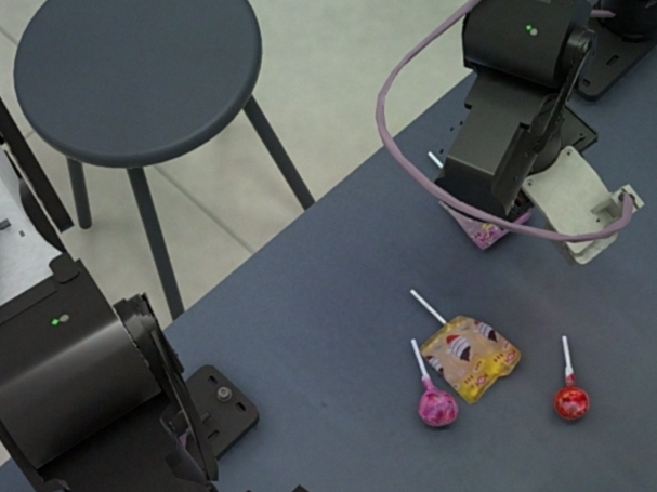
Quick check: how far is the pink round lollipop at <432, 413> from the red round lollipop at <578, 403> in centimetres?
12 cm.
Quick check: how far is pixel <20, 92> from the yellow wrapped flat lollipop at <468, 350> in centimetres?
80 cm.
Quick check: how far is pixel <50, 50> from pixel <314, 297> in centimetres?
69 cm.
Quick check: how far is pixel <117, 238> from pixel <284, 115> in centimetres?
33 cm.
